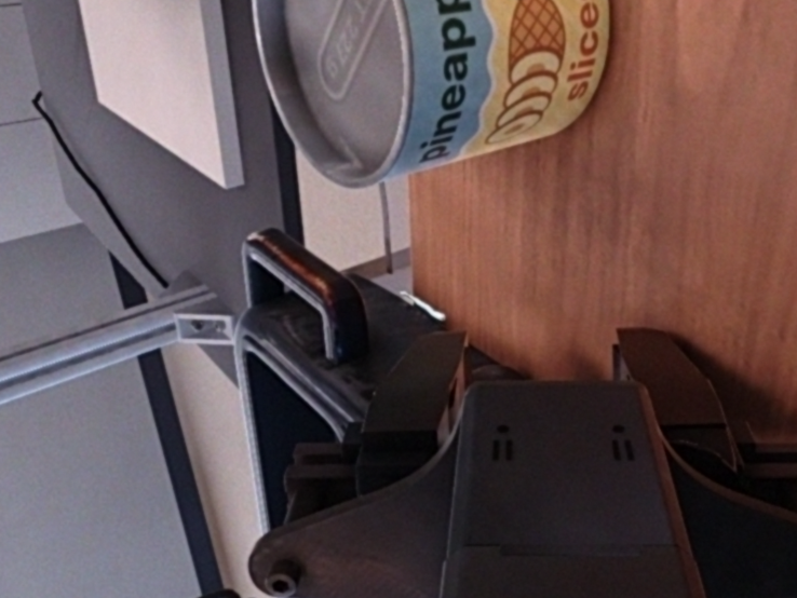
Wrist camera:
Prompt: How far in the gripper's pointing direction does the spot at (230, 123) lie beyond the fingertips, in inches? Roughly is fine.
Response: 8 in.

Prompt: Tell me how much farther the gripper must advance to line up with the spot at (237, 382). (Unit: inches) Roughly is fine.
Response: 10 in.

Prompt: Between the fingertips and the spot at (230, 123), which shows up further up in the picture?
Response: The spot at (230, 123).

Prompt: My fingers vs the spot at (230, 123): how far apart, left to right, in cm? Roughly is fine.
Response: Left by 14 cm.

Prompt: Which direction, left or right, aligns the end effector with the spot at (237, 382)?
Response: Left.

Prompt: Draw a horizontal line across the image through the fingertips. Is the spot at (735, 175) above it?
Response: Yes.

